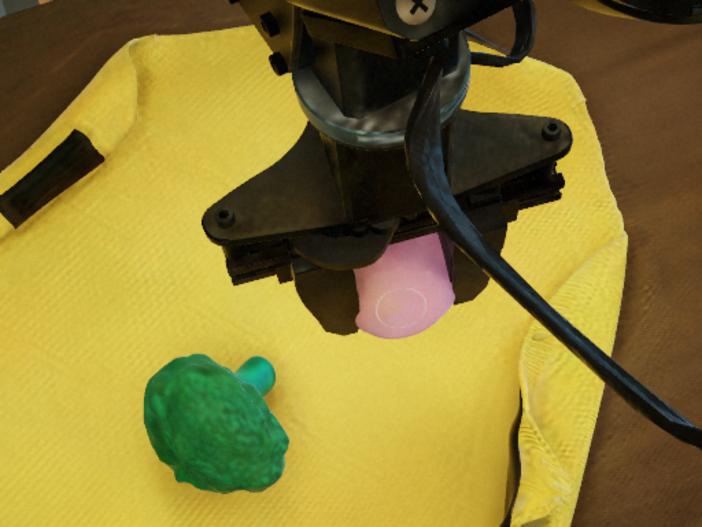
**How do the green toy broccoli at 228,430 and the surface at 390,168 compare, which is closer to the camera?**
surface at 390,168

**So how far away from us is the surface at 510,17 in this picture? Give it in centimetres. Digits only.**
42.0

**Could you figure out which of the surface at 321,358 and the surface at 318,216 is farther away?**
surface at 321,358

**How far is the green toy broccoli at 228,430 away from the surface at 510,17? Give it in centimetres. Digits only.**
24.6

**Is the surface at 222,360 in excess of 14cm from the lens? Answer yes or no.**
yes

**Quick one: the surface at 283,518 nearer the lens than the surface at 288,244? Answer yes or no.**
no

